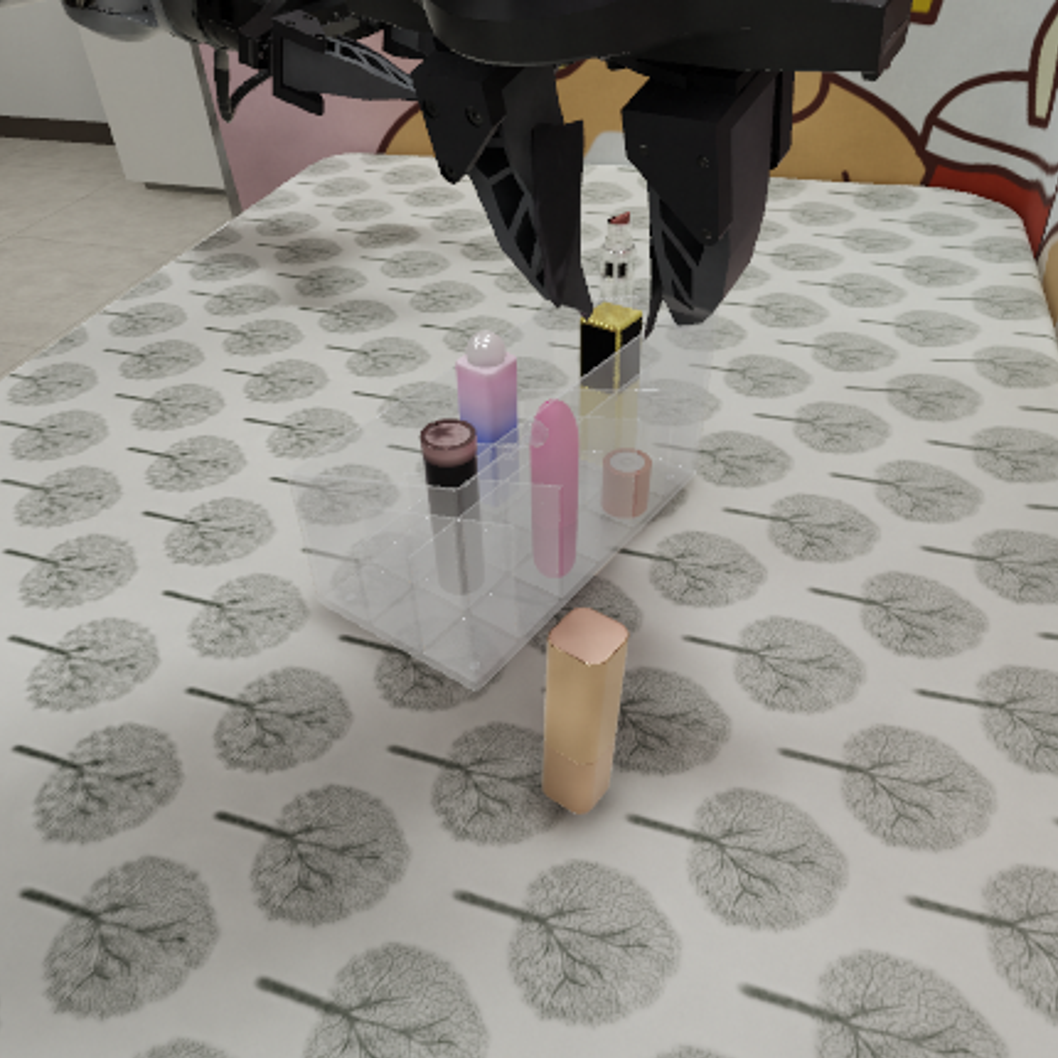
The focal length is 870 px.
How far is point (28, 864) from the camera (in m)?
0.28
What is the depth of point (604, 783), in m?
0.29
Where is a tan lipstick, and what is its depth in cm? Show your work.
Pixel: (579, 781)
Edge pixels: (541, 777), (610, 777)
Size in pixels = 610 - 541 = 69 px
Physical size ≈ 2.3 cm
Depth = focal length × physical size / size in pixels = 870 × 2.3 / 69 = 29.0 cm
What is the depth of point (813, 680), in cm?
33.3
